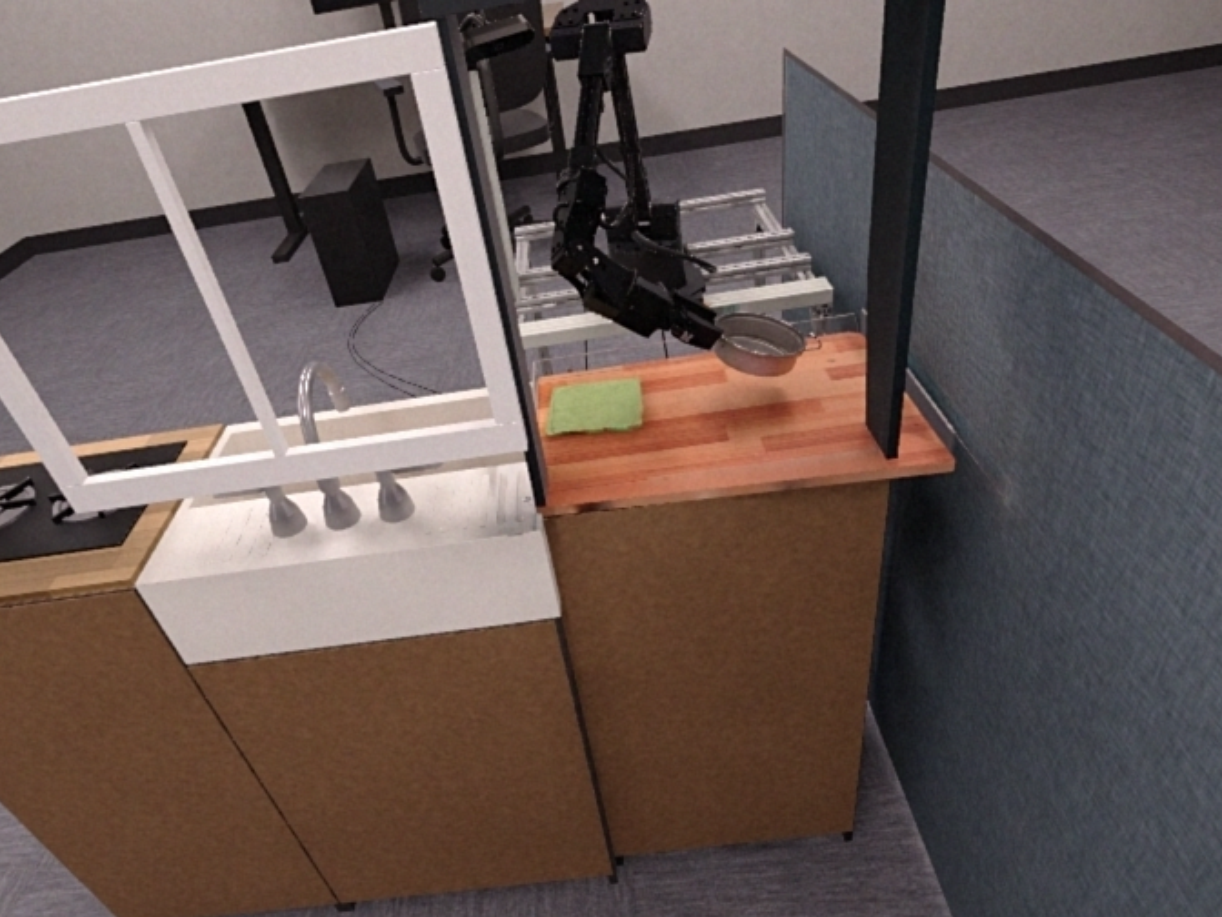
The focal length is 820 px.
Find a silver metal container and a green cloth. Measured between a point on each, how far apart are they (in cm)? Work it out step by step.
Silver metal container: pixel (744, 332), depth ≈ 92.6 cm
Green cloth: pixel (613, 403), depth ≈ 93.7 cm
Gap across the image ≈ 16.6 cm
Depth gap = 93.7 - 92.6 = 1.1 cm
Total distance = sqrt(gap across the image^2 + depth gap^2) = sqrt(16.6^2 + 1.1^2) = 16.6 cm
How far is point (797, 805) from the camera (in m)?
1.142
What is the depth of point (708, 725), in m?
1.028
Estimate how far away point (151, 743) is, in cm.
97.5
